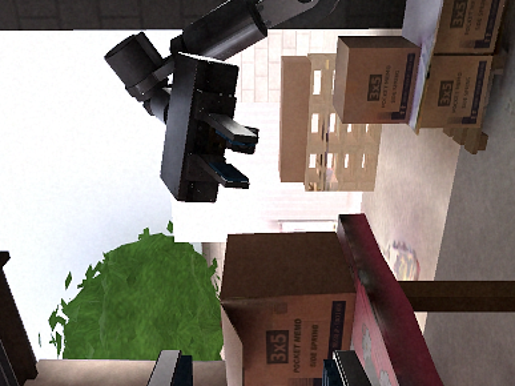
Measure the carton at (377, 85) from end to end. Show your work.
Actual size ~ 39.1 cm
Edges: (377, 36), (377, 123)
Size in the image = 123 - 36 = 87 px
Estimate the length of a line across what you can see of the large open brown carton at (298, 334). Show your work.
Actual size ~ 30.4 cm
Edges: (223, 337), (352, 333)
Size in the image = sqrt((352 - 223)**2 + (337 - 333)**2) = 129 px
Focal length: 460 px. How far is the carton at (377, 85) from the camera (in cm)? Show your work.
Depth = focal length * actual size / size in the image = 460 * 39.1 / 87 = 206.7 cm
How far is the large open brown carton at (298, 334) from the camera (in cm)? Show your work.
Depth = focal length * actual size / size in the image = 460 * 30.4 / 129 = 108.4 cm
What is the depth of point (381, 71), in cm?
192.5
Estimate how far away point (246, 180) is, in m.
0.40
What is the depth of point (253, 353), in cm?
110.1
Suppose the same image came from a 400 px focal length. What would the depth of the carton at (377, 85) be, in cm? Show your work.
Depth = focal length * actual size / size in the image = 400 * 39.1 / 87 = 179.8 cm
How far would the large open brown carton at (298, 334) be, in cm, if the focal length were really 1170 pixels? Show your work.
Depth = focal length * actual size / size in the image = 1170 * 30.4 / 129 = 275.7 cm
